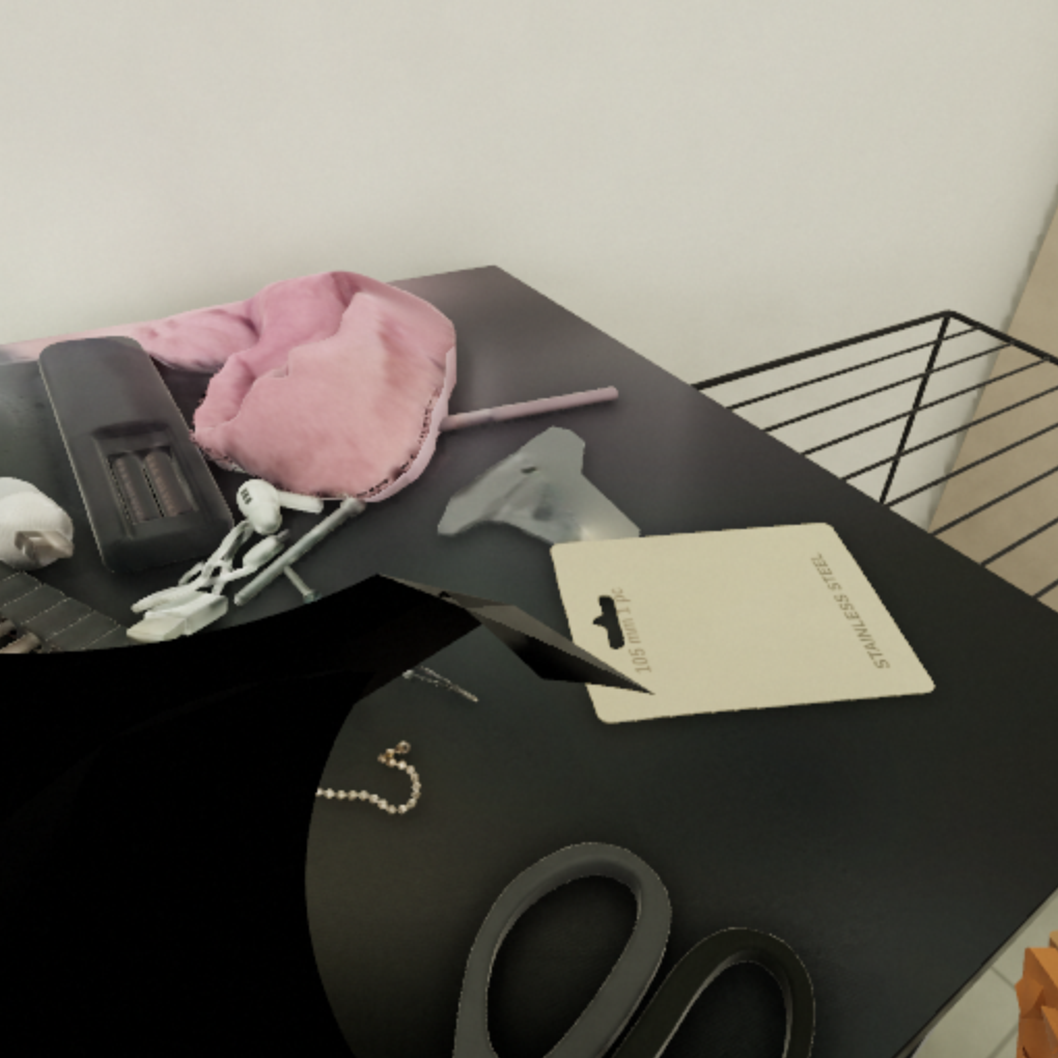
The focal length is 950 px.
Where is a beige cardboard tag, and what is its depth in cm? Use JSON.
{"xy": [673, 610], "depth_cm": 34.9}
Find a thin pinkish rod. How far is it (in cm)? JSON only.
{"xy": [575, 401], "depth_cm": 46.5}
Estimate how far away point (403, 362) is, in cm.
40.6
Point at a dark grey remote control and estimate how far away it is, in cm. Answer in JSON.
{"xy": [96, 395], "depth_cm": 39.3}
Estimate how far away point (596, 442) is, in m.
0.45
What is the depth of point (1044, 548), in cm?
122.2
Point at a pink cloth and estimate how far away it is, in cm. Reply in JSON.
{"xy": [370, 391], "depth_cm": 38.6}
